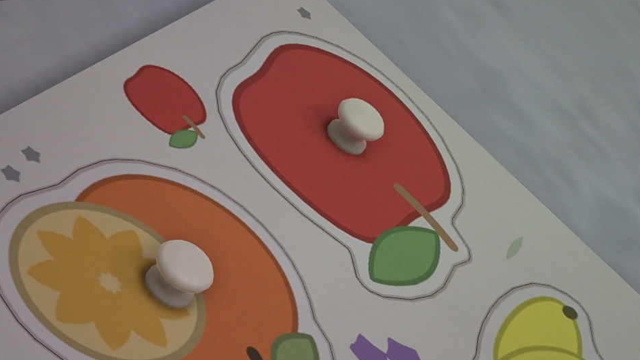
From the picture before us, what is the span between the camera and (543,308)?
37.5 centimetres

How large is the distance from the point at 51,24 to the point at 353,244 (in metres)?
0.076

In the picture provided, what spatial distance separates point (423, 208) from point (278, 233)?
0.150 feet

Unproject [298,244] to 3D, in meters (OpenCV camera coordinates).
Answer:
(-0.004, 0.012, 0.342)

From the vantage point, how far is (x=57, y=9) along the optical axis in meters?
0.363

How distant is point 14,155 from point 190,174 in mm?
39

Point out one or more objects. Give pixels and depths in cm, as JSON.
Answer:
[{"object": "orange fruit peg", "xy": [126, 299], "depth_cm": 30.3}, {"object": "apple peg", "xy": [296, 134], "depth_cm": 36.7}, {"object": "fruit peg puzzle board", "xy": [385, 341], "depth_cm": 33.6}]

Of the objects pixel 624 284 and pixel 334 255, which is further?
pixel 624 284

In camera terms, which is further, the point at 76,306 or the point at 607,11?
the point at 607,11

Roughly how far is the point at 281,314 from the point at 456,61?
0.451ft

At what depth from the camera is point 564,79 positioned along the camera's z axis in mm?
470

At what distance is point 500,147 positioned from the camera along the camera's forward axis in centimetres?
42.7

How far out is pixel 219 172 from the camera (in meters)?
0.343

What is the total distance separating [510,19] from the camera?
1.562ft

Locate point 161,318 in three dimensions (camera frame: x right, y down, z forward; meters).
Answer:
(-0.027, 0.024, 0.305)

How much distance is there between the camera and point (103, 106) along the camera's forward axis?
336 mm

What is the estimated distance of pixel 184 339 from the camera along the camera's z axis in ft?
0.999

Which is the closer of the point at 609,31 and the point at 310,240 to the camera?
the point at 310,240
